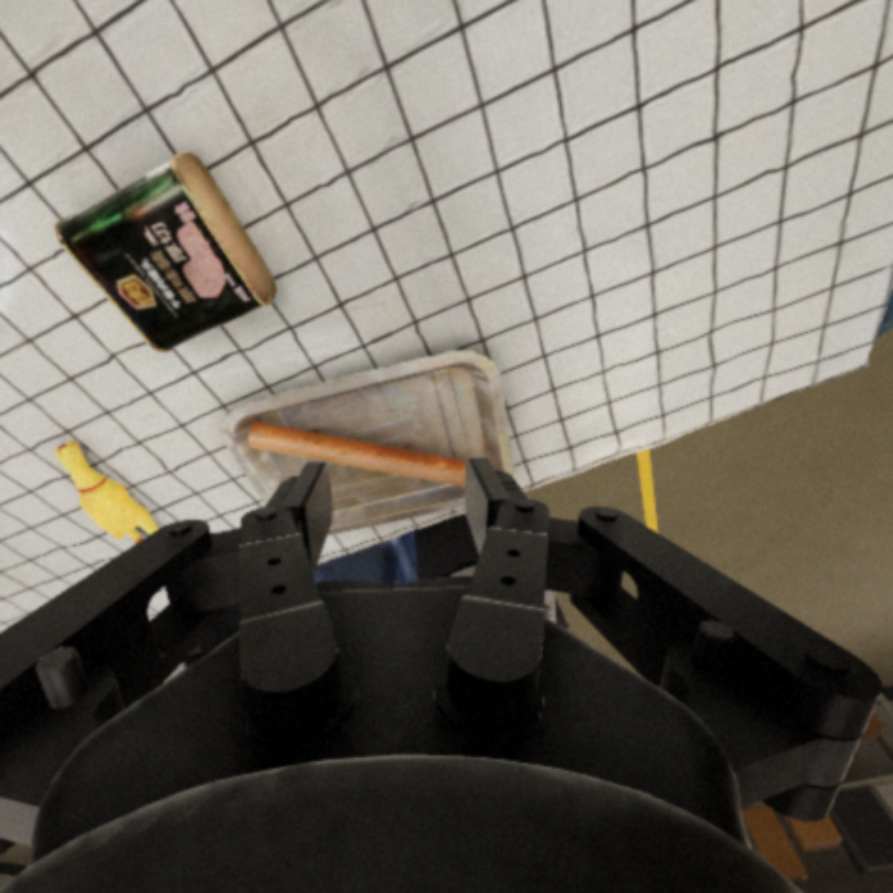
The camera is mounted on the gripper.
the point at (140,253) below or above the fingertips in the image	above
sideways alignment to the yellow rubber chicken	28.7 centimeters left
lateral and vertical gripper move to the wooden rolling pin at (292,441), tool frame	9.6 centimeters left and 6.0 centimeters down
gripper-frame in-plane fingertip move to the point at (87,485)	29.7 centimeters left and 10.6 centimeters down
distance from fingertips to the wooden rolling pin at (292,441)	27.2 centimeters
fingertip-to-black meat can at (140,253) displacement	15.7 centimeters left, 8.7 centimeters up and 16.7 centimeters forward
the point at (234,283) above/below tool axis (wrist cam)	7.0 centimeters up
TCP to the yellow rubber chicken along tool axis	26.8 centimeters
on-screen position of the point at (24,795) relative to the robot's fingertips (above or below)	below
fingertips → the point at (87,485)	41.1 centimeters
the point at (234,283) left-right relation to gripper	left
